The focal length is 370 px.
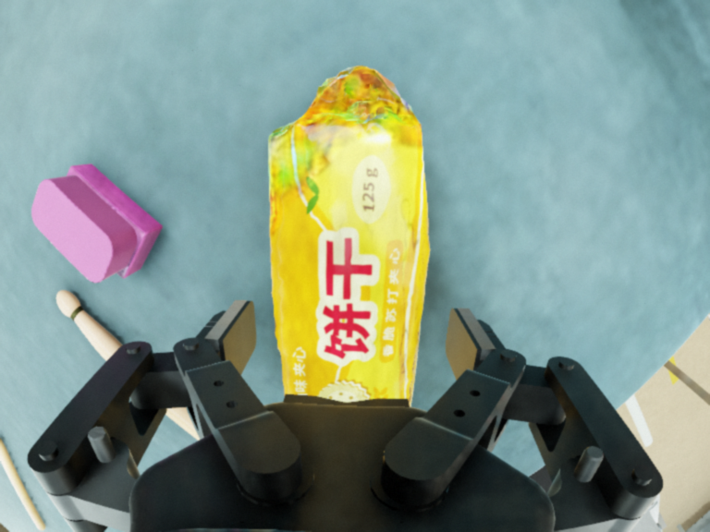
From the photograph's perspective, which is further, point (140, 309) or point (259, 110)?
point (140, 309)

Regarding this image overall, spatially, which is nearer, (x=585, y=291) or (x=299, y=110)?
(x=299, y=110)

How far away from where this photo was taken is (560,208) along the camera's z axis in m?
0.172

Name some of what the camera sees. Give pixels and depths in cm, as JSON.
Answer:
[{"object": "drumstick", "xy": [96, 336], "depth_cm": 18.3}, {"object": "purple toy block", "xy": [122, 244], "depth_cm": 14.6}, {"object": "yellow biscuit pack", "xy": [366, 287], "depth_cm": 12.5}]

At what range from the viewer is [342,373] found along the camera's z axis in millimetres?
136

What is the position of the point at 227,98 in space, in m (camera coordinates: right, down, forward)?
(-0.062, -0.081, 0.158)

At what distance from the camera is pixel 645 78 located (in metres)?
0.147

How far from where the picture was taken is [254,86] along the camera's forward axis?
0.156m

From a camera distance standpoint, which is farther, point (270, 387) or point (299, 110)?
point (270, 387)

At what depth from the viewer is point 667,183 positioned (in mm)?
165

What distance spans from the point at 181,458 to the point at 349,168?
93 mm

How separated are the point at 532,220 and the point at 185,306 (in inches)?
7.61

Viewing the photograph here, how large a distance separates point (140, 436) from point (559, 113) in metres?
0.222

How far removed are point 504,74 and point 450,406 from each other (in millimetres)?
157

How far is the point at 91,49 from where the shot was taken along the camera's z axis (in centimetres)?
14.5

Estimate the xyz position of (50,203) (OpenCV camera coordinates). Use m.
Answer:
(-0.147, -0.030, 0.132)

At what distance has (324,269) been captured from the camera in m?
0.123

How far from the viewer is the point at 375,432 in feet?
0.243
